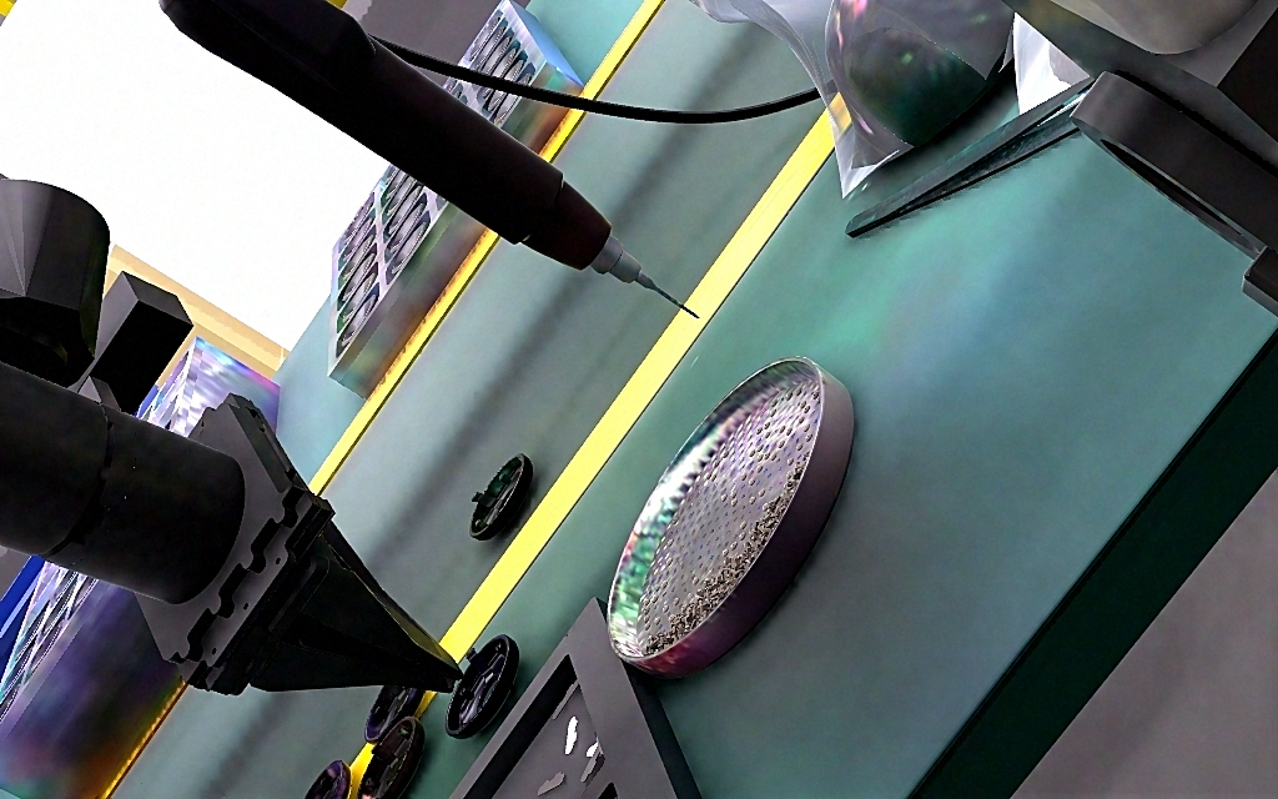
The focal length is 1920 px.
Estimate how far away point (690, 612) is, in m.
0.602
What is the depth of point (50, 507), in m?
0.624
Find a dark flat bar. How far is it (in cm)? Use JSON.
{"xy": [1007, 137], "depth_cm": 59.8}
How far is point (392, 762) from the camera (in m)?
0.787
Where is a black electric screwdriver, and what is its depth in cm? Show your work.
Position in the image: (401, 119)
Endpoints: (416, 179), (464, 103)
Apparent span = √((464 - 416)² + (179 - 103)²) = 90 px
Actual span ≈ 3.0 cm
Distance = focal length × actual span / apparent span = 1920 × 3.0 / 90 = 64.0 cm
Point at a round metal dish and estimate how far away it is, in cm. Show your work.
Position in the image: (761, 480)
Endpoints: (634, 666), (829, 374)
Apparent span = √((829 - 634)² + (666 - 374)²) = 351 px
Actual span ≈ 10.9 cm
Distance = focal length × actual span / apparent span = 1920 × 10.9 / 351 = 59.6 cm
